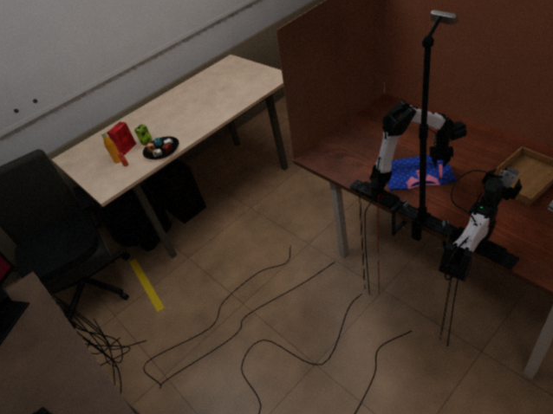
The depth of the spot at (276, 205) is 328 cm.
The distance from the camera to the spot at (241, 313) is 266 cm.
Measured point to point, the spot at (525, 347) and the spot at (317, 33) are 187 cm apart.
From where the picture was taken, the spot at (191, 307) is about 276 cm away.
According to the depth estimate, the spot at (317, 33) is 212 cm from the camera.
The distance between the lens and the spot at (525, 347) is 220 cm.
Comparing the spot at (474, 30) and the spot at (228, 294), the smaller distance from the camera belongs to the spot at (474, 30).
